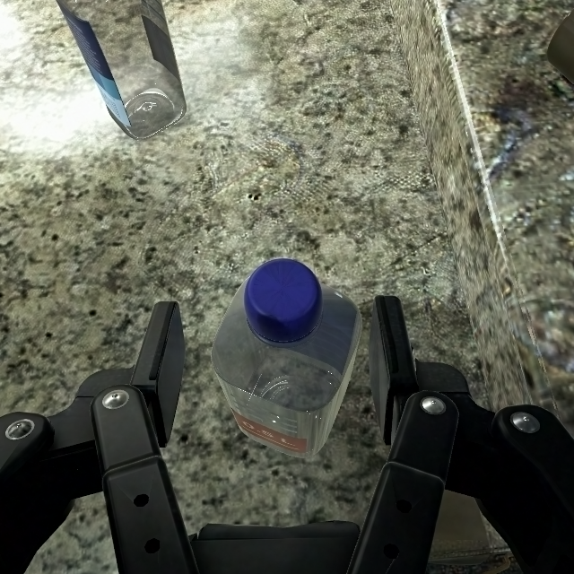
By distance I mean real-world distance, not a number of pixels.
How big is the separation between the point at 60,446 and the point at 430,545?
0.077 meters

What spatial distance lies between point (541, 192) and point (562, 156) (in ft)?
0.098

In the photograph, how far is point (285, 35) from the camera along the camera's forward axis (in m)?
0.526

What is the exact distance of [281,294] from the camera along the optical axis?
20.6cm

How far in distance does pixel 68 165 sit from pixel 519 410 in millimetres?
433

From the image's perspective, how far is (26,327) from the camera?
1.310 feet

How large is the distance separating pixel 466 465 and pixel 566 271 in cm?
19.6

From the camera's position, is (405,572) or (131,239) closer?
(405,572)

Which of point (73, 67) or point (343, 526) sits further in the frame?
point (73, 67)

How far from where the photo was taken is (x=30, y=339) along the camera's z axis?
39.5 cm

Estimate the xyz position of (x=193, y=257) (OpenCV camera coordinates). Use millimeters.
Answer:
(-71, -22, 422)

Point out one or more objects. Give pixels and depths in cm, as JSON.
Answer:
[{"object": "empty water bottle", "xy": [136, 56], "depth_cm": 39.9}]

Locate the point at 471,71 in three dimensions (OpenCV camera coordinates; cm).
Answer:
(11.4, -13.4, 34.4)

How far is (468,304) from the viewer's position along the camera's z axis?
0.396 meters

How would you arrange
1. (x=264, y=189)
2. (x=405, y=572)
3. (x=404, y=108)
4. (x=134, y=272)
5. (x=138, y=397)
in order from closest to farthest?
(x=405, y=572), (x=138, y=397), (x=134, y=272), (x=264, y=189), (x=404, y=108)

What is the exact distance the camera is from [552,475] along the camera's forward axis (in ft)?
0.349

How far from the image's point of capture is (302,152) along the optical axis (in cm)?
46.5

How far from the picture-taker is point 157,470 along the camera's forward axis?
103 mm
